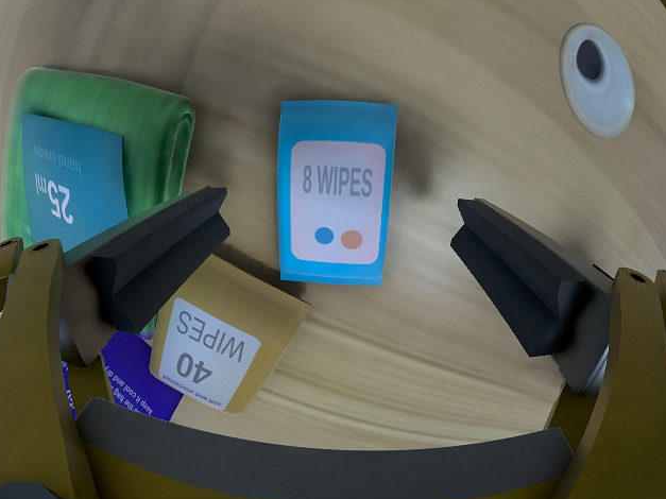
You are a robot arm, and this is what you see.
What is the distance between the camera and the light blue pack @ x=348, y=165? Roughly is fine.
=> roughly 0.13 m
How far away from the viewer does the gold pack @ x=221, y=316 sit? Roughly is fine.
=> roughly 0.15 m
Which sits further from the lens, the surface at x=168, y=413 or the surface at x=393, y=116?
=> the surface at x=168, y=413
Would you say the surface at x=306, y=219 sits under 0.3 m away from the camera? (yes/no)
=> yes
Which is further into the scene, the surface at x=311, y=236 or the surface at x=144, y=295?
=> the surface at x=311, y=236
quick q: the surface at x=150, y=316 under 0.15 m from the cam? (yes/no)
=> yes
